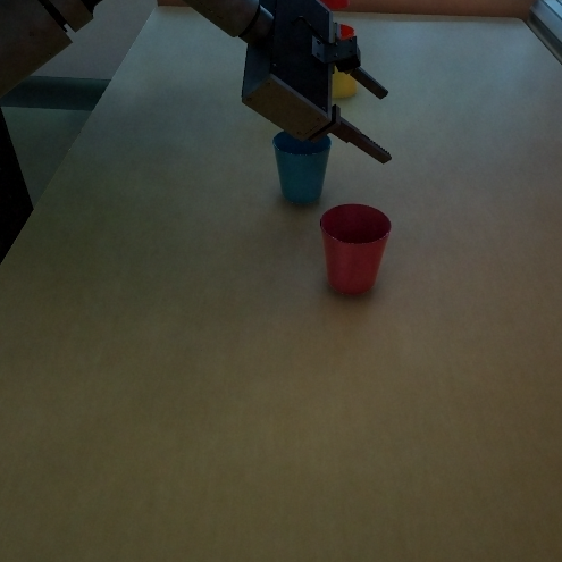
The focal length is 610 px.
In three-dimensional space, how far apart are the spot at (400, 101) and the magenta plastic cup at (362, 242) in millimeters? Number only.
=> 490
How far from the spot at (456, 528) is the spot at (429, 123) in millimeters? Number only.
=> 724
Find the distance between the magenta plastic cup at (362, 242) and the camera. Use millimeters. Number only.
=> 701
Depth check: which is nearer the camera, the spot at (372, 425) or the spot at (41, 33)?
=> spot at (41, 33)
How much farther off is the spot at (429, 123) than the spot at (469, 492) in millimeters? Number only.
=> 519
Range to the spot at (456, 528) in millimeters? Number only.
=> 476
The spot at (400, 101) or the spot at (293, 387): which one is farther away from the camera?
=> spot at (400, 101)
The spot at (469, 492) to the spot at (293, 387), how far in millimeters? Number only.
=> 185
